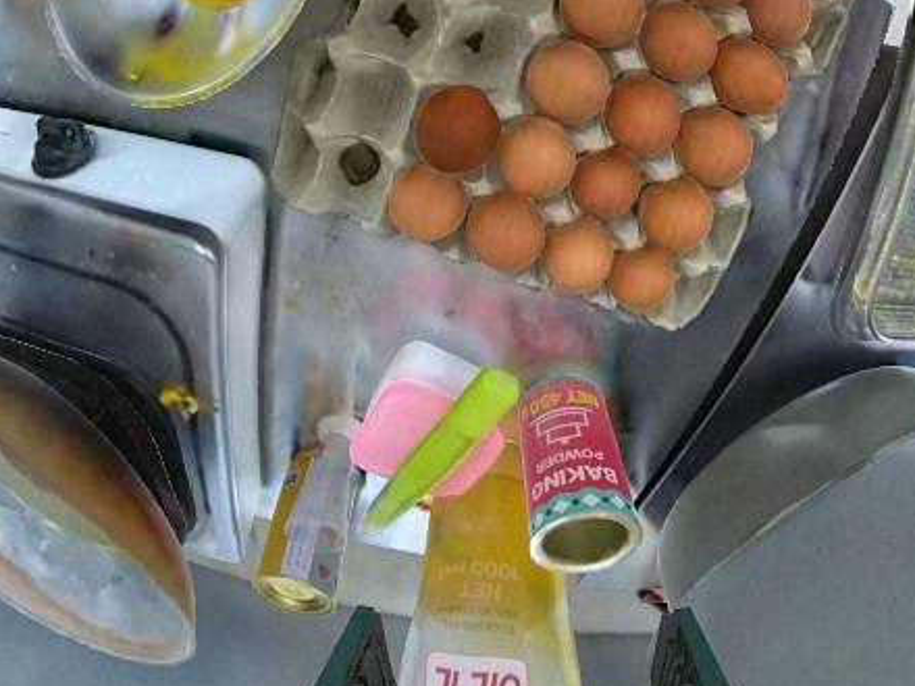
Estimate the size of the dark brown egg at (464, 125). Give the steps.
Actual span ~ 4.7 cm
Edges: (418, 149), (496, 110)
Span in the image = sqrt((496 - 418)**2 + (149 - 110)**2) = 87 px
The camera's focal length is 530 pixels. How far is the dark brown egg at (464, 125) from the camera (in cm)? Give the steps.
Distance = focal length * actual span / span in the image = 530 * 4.7 / 87 = 28.6 cm
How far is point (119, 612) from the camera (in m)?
0.291
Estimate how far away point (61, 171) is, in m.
0.224
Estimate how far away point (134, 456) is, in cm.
29.8
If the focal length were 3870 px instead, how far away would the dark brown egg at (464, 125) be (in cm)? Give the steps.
Distance = focal length * actual span / span in the image = 3870 * 4.7 / 87 = 209.1 cm
